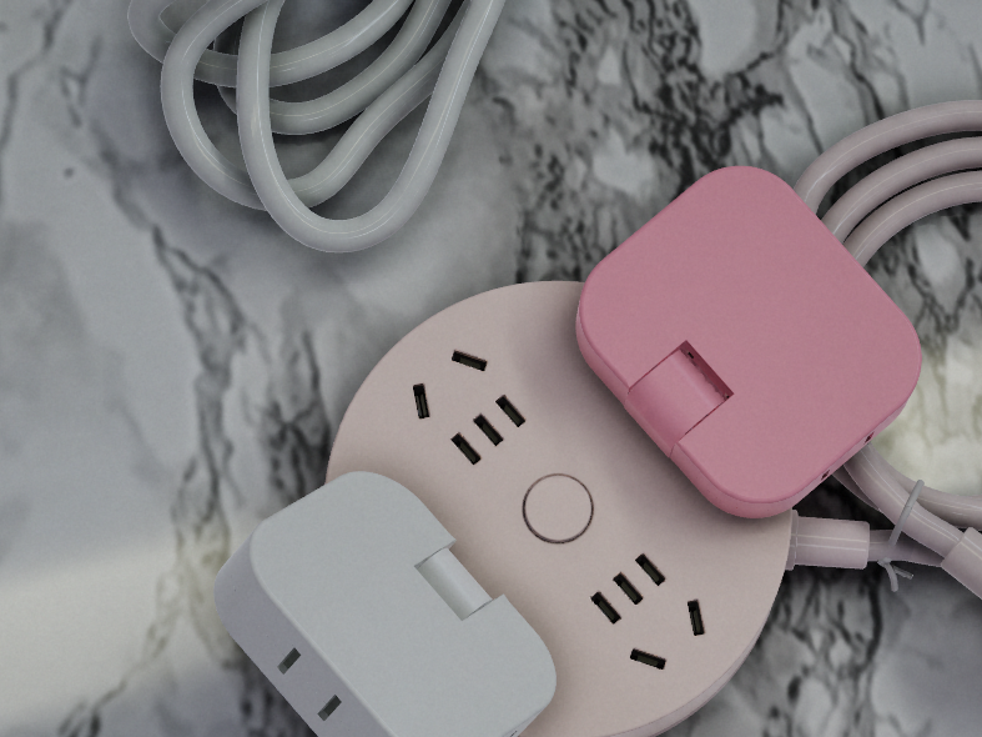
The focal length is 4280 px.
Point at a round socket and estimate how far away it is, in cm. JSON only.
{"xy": [481, 449], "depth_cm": 92.1}
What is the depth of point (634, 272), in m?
0.910
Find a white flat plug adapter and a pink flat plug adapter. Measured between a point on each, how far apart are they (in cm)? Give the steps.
White flat plug adapter: at (306, 597), depth ≈ 87.0 cm
Pink flat plug adapter: at (719, 274), depth ≈ 91.1 cm
Offset across the image ≈ 11.0 cm
Depth offset = 91.1 - 87.0 = 4.1 cm
Straight-line distance = √(offset across the image² + depth offset²) = √(11.0² + 4.1²) = 11.7 cm
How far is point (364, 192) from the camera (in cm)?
95.8
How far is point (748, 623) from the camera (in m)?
0.916
